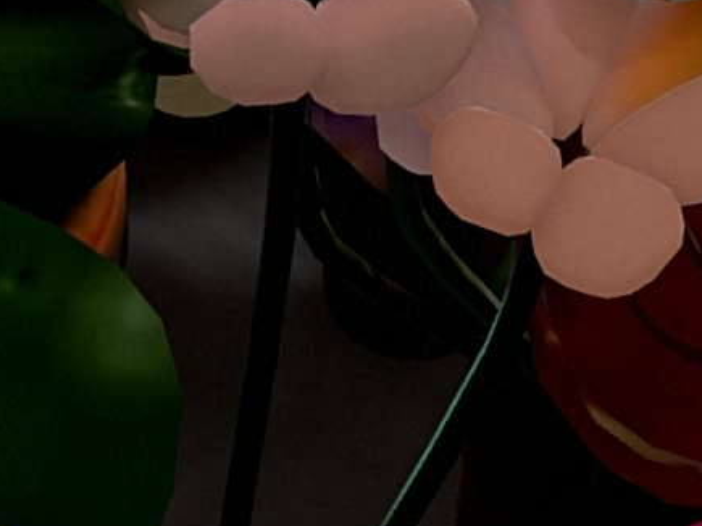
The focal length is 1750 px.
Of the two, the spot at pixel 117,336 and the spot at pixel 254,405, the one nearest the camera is the spot at pixel 117,336.
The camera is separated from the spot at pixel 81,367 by 18.9 centimeters.
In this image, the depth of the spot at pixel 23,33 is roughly 25.3 centimeters.
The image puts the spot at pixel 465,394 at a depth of 21.2 centimeters.
